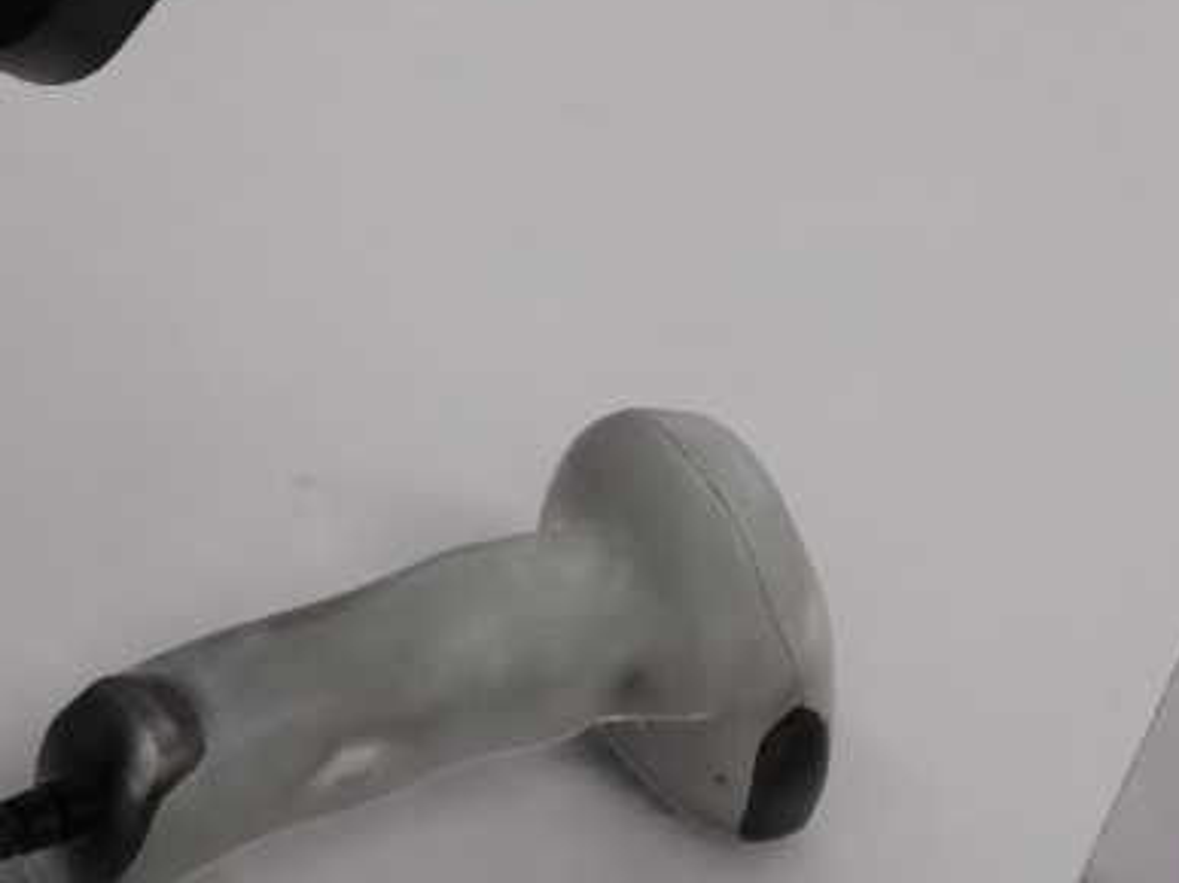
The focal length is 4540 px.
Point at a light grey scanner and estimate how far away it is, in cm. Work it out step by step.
Position in the image: (696, 601)
Opposite edges: (134, 663), (831, 616)
Span in the image = √((831 − 134)² + (663 − 616)²) = 699 px
Physical span ≈ 13.0 cm
Depth = focal length × physical span ÷ span in the image = 4540 × 13.0 ÷ 699 = 84.4 cm
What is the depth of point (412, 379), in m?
0.95
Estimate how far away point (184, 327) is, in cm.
93.3
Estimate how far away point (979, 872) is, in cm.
89.9
